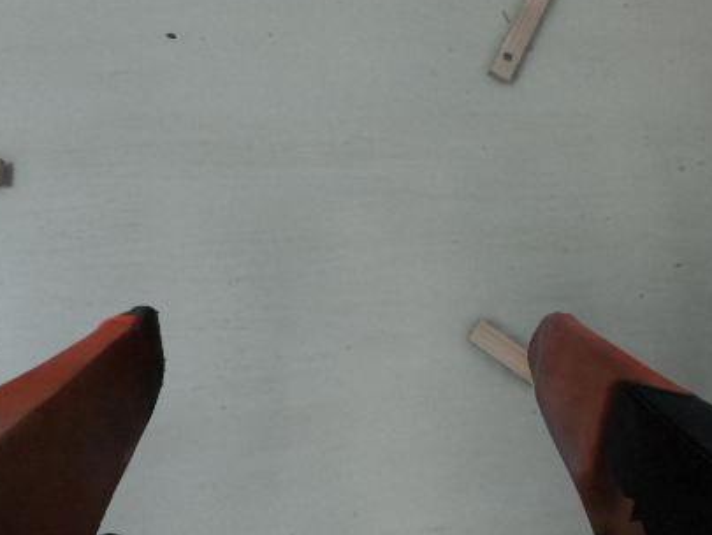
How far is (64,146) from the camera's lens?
0.323 m

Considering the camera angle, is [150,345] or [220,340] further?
[220,340]

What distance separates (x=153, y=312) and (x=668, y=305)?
38.1 centimetres

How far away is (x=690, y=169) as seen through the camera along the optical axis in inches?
15.84

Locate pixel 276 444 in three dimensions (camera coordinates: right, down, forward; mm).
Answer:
(-50, 110, 317)

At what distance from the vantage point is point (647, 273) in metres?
0.381

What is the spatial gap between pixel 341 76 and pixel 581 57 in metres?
0.198

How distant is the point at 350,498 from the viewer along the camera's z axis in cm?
32.0

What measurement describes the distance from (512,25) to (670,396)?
375 millimetres

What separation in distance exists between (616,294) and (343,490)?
0.237 meters

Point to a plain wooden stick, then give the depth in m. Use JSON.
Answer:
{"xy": [487, 338], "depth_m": 0.344}

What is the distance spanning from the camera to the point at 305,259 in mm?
339

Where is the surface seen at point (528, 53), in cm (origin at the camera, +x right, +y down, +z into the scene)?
(13.6, -17.1, 39.5)

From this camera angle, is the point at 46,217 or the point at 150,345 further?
the point at 46,217

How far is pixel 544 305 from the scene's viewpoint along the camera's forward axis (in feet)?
1.189

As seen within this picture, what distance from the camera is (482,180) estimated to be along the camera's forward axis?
1.216 ft

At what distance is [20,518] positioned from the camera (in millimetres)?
74
